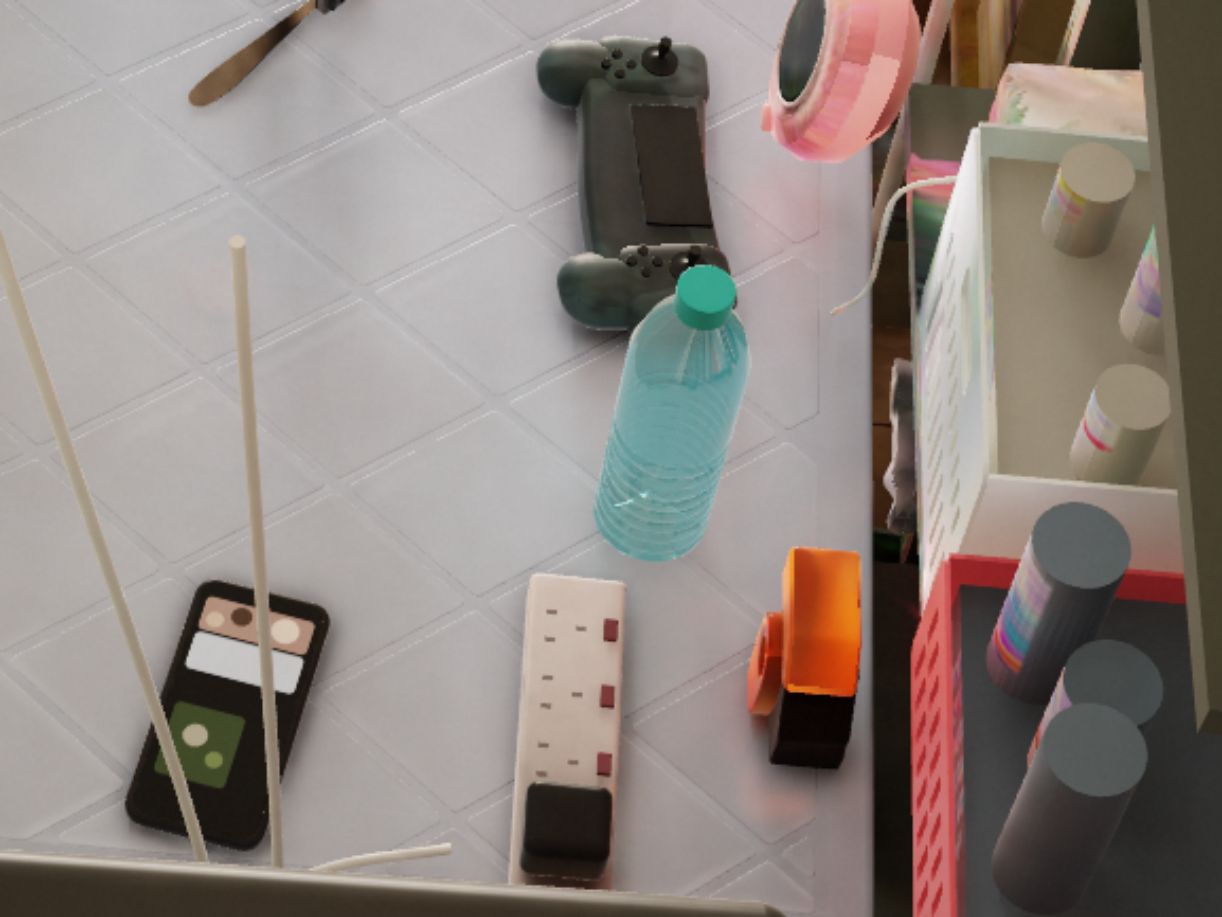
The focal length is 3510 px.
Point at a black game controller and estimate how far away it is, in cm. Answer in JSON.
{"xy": [663, 138], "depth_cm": 218.0}
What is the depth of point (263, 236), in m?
2.145
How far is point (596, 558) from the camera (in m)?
2.042
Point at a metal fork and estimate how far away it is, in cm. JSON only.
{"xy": [259, 47], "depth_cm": 221.8}
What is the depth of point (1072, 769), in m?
1.651
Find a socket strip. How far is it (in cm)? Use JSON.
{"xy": [572, 663], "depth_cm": 196.8}
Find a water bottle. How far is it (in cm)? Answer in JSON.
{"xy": [655, 439], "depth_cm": 193.0}
